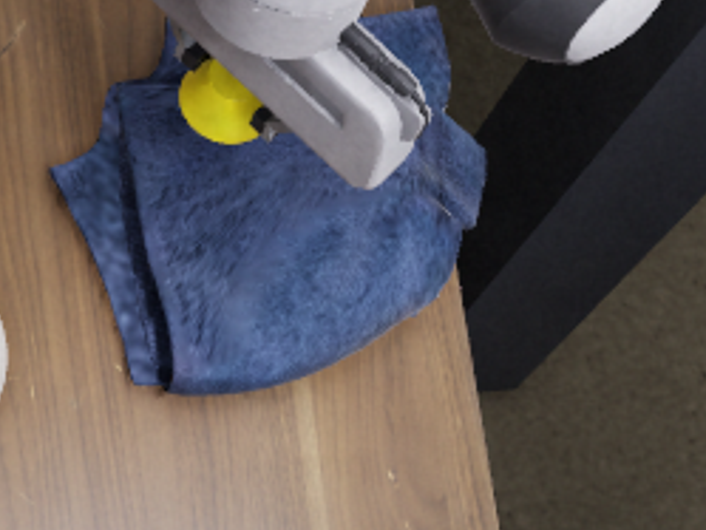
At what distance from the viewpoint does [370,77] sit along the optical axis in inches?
41.08

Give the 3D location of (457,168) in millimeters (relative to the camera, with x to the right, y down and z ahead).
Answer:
(68, -63, 1367)

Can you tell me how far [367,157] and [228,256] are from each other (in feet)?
0.771

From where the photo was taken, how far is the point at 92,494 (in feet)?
4.122

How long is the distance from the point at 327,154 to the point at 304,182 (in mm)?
201

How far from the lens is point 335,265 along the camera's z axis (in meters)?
1.277

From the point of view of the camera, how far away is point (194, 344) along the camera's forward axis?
1263 millimetres

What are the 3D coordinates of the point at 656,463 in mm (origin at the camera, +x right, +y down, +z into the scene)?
(336, 221, 2328)

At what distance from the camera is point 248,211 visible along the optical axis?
4.239ft

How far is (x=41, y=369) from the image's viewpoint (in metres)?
1.277

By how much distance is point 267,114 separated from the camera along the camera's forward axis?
114.0 cm

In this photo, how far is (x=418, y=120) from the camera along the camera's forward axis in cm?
103.9

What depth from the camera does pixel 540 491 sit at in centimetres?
228.0

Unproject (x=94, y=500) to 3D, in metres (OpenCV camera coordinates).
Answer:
(-0.150, 0.137, 1.256)
